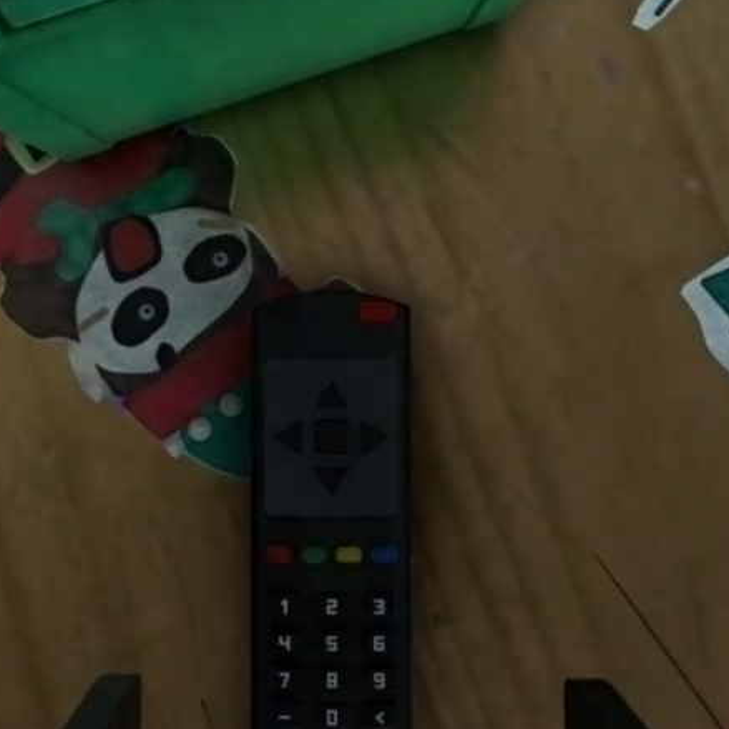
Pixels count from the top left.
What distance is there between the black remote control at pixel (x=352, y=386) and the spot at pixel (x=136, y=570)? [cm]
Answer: A string stretched from the black remote control at pixel (x=352, y=386) to the spot at pixel (x=136, y=570) would measure 7.5 cm.
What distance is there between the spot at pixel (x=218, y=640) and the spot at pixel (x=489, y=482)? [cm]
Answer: A string stretched from the spot at pixel (x=218, y=640) to the spot at pixel (x=489, y=482) would measure 8.0 cm.
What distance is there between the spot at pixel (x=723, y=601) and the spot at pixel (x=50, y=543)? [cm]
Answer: A string stretched from the spot at pixel (x=723, y=601) to the spot at pixel (x=50, y=543) would measure 17.2 cm.
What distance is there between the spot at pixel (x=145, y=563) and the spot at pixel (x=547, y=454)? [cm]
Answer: A string stretched from the spot at pixel (x=145, y=563) to the spot at pixel (x=547, y=454) would measure 10.7 cm.
